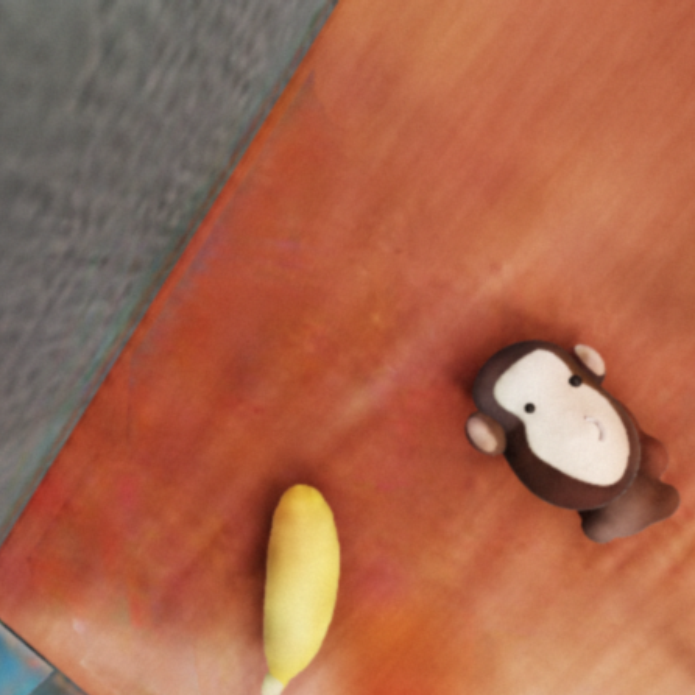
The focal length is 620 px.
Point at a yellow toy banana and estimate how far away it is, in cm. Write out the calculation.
Position in the image: (303, 513)
Edge pixels: (295, 676), (308, 486)
Apparent size = sqrt((308 - 295)^2 + (676 - 486)^2) = 190 px
True size: about 6.0 cm
Distance = focal length * true size / apparent size = 620 * 6.0 / 190 = 19.6 cm
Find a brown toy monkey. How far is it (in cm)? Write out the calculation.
Position in the image: (557, 391)
Edge pixels: (486, 361), (676, 510)
Apparent size = sqrt((676 - 486)^2 + (510 - 361)^2) = 241 px
True size: about 6.2 cm
Distance = focal length * true size / apparent size = 620 * 6.2 / 241 = 16.0 cm
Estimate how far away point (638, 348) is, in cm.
18.0
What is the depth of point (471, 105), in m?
0.18
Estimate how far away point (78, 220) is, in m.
0.15
